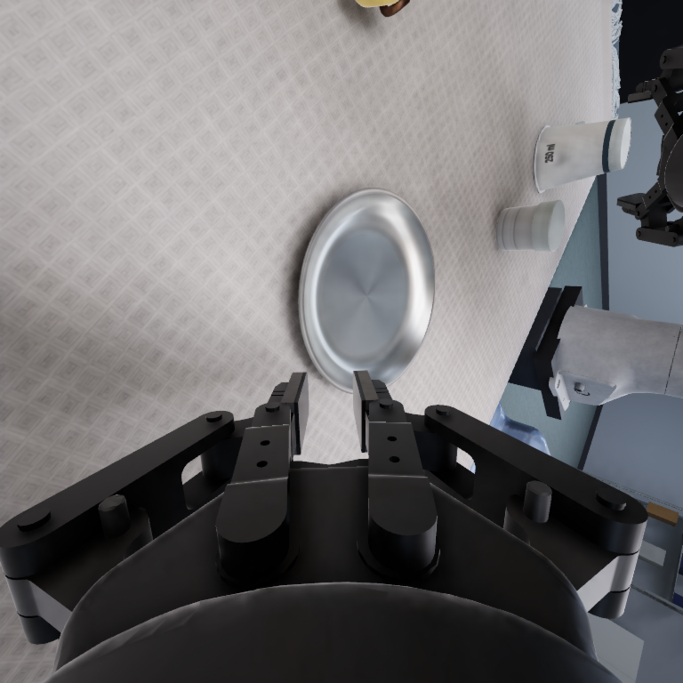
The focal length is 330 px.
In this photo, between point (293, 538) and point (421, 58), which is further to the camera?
point (421, 58)

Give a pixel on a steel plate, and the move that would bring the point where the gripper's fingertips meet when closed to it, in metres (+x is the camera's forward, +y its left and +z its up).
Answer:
[373, 306], offset (0.094, -0.030, 0.052)

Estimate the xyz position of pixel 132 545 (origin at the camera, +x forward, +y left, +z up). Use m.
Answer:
(0.070, 0.045, -0.044)

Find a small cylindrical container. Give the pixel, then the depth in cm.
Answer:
(512, 219), 35.4 cm

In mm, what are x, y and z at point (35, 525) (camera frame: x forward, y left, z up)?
(64, 60, -36)

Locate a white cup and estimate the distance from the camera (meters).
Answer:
[606,145], 0.361 meters

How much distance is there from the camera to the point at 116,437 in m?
0.148

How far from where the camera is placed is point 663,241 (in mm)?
288

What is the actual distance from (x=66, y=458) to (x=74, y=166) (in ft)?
0.379

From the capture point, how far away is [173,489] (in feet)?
0.291

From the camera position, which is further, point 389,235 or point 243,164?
point 389,235

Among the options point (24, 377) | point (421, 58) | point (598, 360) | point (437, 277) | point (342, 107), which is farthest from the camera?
point (598, 360)

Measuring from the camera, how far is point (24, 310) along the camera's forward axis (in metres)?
0.120

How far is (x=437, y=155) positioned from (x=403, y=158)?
47 millimetres

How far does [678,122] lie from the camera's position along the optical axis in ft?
0.820

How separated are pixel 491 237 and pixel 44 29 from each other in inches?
14.55

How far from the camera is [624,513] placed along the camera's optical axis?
0.066 m

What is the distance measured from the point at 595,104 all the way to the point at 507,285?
401 millimetres

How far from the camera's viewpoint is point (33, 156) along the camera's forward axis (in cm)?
11.5

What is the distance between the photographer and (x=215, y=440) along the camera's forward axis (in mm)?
101
